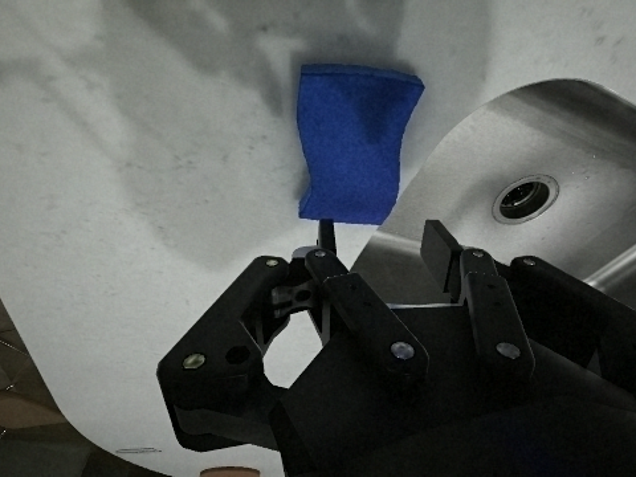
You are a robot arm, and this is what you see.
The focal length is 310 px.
### Tell me how much more distant point <89, 176> is than point <194, 61>.
57 millimetres

### Find the difference in distance from the camera, point <269, 472> versus the blue sponge at pixel <362, 188>.
787 millimetres

### Which is nearer in depth, point <129, 167> or point <48, 52>?
Point <48, 52>

